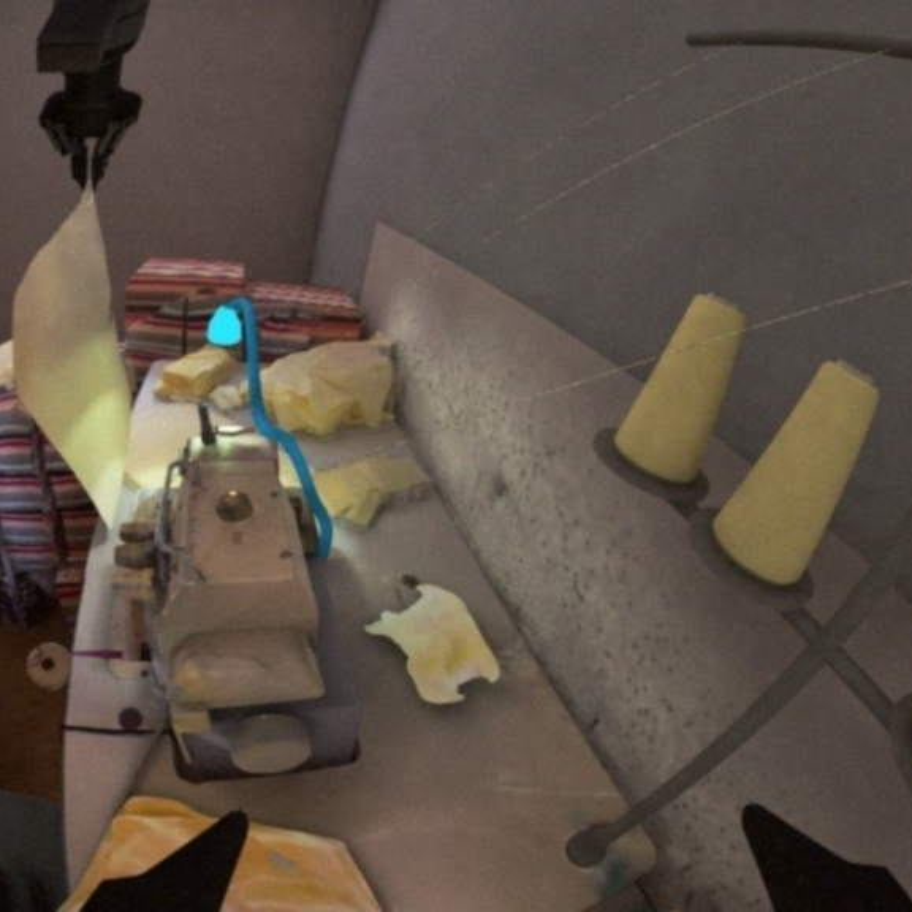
Can you tell me how I should move the hand, sideways, vertically and forward or back, to get to the spot at pixel (798,230) in cm?

24.8 cm to the right, 23.4 cm up, 23.8 cm forward

Camera view: the overlock sewing machine located at (247,643) left or right of the gripper?

left

Please report the left/right offset of the spot at pixel (353,695) from the gripper. Answer in cm.

10.9 cm to the left

Given the gripper's current pointing direction, how far ahead of the fingertips is the overlock sewing machine located at (247,643) in cm?

22.8 cm

How far in front of the tool tip does the spot at pixel (353,695) sit along the tool axis, ignoring sideways offset in cm?

27.6 cm

